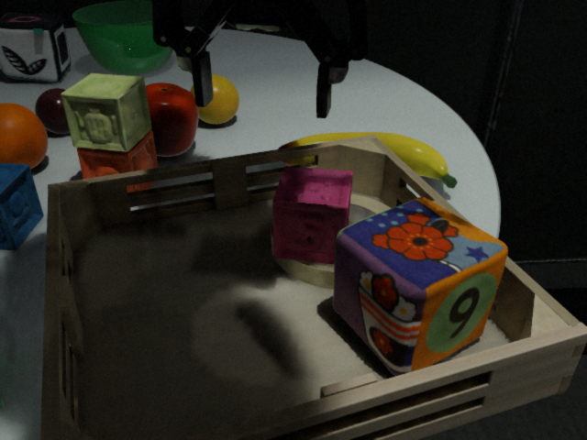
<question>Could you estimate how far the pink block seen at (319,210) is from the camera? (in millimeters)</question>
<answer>389mm.</answer>
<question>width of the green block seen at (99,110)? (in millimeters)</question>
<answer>I'd put it at 74mm.</answer>
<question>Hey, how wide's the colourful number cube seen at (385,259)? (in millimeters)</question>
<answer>Just about 101mm.</answer>
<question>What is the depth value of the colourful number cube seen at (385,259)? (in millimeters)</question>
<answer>Looks like 323mm.</answer>
